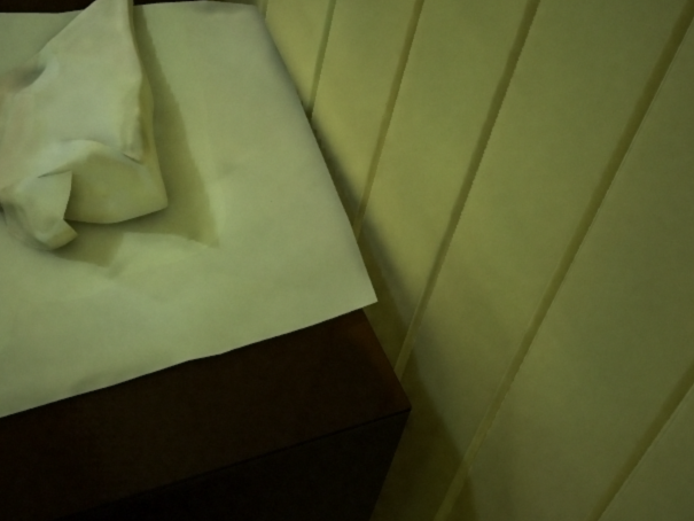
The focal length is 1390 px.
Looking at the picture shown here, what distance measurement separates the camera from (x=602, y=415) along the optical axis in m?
0.657

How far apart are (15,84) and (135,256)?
0.153 metres

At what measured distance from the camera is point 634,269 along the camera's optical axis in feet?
1.974

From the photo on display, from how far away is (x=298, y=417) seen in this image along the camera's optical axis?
30.72 inches

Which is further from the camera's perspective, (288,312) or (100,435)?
(288,312)

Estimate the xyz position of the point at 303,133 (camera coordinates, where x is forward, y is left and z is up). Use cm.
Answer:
(90.0, 2.8, 8.2)

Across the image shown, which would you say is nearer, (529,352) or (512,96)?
(512,96)

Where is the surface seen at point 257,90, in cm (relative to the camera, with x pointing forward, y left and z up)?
(91.5, 5.9, 11.2)

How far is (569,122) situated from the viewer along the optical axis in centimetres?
62.1

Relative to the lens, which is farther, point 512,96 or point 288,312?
point 288,312

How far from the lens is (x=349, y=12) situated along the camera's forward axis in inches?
31.96

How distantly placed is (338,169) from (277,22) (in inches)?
4.49

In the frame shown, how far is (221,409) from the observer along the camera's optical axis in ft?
2.546

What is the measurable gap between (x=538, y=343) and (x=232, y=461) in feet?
0.599

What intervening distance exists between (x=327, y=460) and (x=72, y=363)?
156 millimetres

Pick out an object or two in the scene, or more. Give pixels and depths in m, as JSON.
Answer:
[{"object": "crumpled white sheet", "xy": [48, 180], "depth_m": 0.816}]

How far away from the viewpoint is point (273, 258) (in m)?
0.838

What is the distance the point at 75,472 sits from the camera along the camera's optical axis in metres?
0.740
